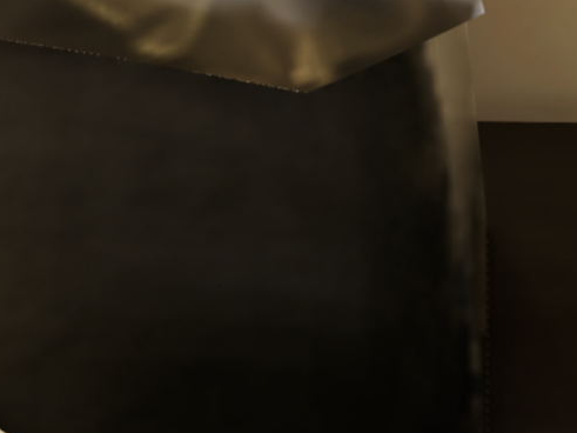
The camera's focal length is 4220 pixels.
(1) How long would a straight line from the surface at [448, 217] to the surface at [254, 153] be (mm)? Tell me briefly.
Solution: That's roughly 55 mm.
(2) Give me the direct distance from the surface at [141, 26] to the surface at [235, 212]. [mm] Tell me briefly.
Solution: It comes to 80 mm.
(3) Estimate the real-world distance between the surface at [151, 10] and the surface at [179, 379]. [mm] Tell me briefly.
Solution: approx 128 mm
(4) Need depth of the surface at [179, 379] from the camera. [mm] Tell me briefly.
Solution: I'd estimate 888 mm.
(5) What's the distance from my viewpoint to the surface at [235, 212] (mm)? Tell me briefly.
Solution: Close to 853 mm.
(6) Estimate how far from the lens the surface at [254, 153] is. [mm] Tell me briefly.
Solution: Close to 841 mm.
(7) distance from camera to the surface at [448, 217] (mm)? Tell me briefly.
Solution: I'd say 877 mm.
